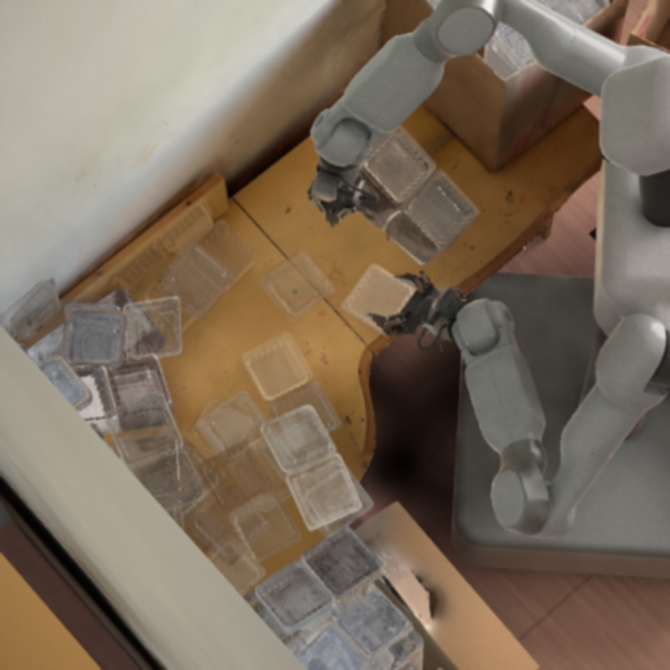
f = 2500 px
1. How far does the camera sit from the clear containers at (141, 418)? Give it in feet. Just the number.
14.1
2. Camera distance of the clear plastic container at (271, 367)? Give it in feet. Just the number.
14.7
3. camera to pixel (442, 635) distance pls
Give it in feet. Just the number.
14.3
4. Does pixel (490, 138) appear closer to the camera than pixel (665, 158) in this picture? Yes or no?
No
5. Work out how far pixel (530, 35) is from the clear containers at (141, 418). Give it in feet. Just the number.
3.1
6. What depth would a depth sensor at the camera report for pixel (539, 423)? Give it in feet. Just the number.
13.5
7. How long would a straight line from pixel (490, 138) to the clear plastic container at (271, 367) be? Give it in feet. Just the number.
1.9
